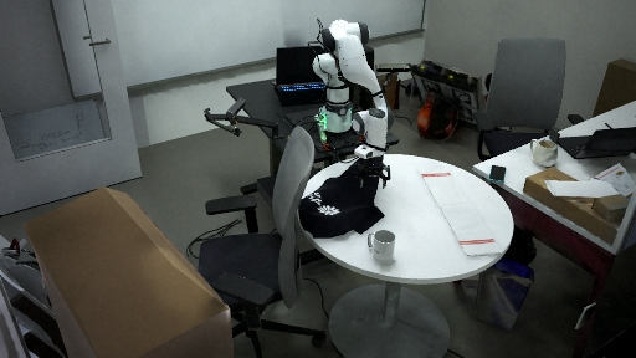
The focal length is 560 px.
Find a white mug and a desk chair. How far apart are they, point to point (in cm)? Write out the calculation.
White mug: at (384, 243), depth ≈ 202.8 cm
Desk chair: at (529, 64), depth ≈ 345.7 cm
Gap in the image plane ≈ 143.2 cm
Depth gap = 345.7 - 202.8 = 142.9 cm
Total distance = sqrt(gap in the image plane^2 + depth gap^2) = sqrt(143.2^2 + 142.9^2) = 202.3 cm
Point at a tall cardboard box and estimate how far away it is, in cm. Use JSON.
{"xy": [136, 308], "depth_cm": 109.9}
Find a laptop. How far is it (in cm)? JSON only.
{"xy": [593, 148], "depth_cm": 271.7}
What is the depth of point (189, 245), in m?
3.27
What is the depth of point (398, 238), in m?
2.21
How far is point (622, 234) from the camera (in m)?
2.14
